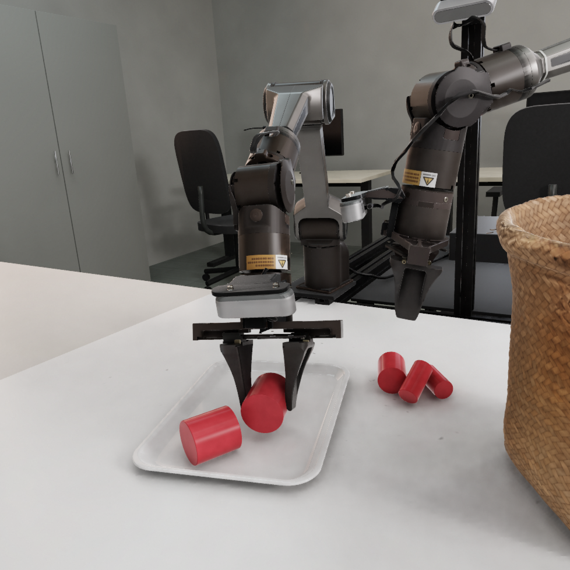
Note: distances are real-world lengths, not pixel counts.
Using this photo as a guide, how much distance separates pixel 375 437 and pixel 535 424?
0.187 meters

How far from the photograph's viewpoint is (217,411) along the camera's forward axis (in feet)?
1.781

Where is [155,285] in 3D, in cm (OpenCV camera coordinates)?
(-29.7, 0.2, 121.8)

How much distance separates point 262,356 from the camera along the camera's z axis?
790 mm

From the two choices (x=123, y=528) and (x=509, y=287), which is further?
(x=509, y=287)

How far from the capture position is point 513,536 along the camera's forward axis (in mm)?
421

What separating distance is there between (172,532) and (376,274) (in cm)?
86.3

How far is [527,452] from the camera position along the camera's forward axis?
0.441 meters

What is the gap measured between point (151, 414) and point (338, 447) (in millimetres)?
236

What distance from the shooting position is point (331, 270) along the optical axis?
1.011m

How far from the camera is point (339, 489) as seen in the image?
48.9 centimetres

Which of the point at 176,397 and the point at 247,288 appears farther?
the point at 176,397

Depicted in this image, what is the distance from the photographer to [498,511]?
44.9 cm

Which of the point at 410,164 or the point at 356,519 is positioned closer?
the point at 356,519

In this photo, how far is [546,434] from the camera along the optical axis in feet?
1.337

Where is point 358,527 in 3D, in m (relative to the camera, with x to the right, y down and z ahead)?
(0.061, 0.202, 0.442)

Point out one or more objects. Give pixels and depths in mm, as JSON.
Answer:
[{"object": "red cylinder", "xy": [391, 364], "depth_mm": 653}]

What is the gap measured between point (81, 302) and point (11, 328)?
0.164 meters
